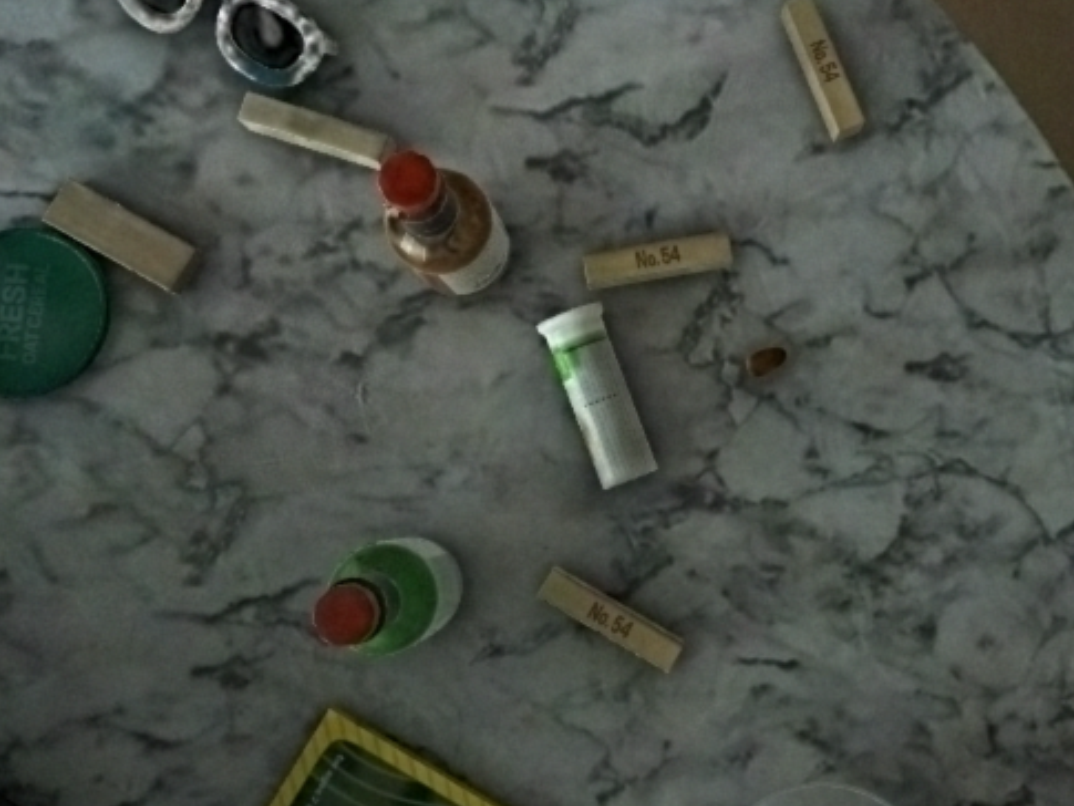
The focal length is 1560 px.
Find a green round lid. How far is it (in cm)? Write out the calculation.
Position in the image: (40, 306)
Endpoints: (21, 228), (21, 398)
Span in pixels = 398 - 228 = 170 px
Physical span ~ 8.5 cm
Depth = focal length * physical span / span in pixels = 1560 * 8.5 / 170 = 78.0 cm
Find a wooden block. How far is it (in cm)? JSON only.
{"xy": [253, 105], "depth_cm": 77.7}
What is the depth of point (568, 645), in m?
0.78
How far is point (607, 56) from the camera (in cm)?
81.8
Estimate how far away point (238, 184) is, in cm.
79.6
